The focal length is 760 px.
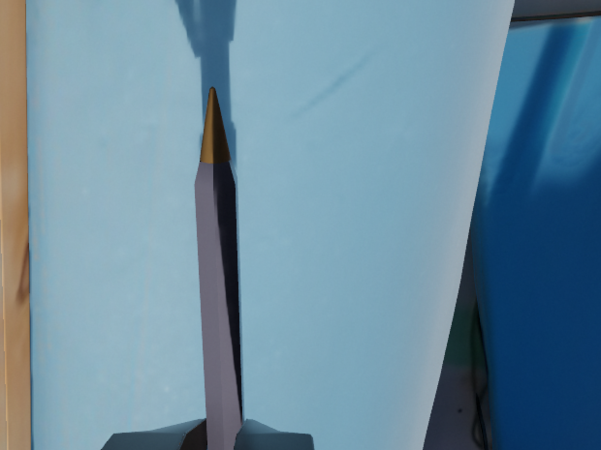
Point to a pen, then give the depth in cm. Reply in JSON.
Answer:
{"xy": [220, 235], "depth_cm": 13.6}

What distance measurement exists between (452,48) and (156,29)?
0.105 metres

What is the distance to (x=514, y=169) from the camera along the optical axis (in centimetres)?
73.5

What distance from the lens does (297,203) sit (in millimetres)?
229

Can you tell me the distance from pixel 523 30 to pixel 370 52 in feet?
1.755

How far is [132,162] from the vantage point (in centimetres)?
20.6

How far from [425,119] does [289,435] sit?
0.152 meters

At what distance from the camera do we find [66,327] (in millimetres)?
224

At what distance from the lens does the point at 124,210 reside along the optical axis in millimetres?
211

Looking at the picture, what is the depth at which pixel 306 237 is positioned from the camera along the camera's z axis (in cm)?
23.6

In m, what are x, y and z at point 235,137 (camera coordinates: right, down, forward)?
(-0.018, -0.024, 0.213)

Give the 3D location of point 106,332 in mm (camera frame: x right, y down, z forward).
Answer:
(-58, 32, 225)

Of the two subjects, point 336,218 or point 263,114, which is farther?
point 336,218

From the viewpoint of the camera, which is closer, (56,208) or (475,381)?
(56,208)

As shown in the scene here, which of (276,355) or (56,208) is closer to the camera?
(56,208)

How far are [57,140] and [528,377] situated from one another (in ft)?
2.268

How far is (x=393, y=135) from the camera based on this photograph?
0.241 m

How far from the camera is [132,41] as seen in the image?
7.67 inches
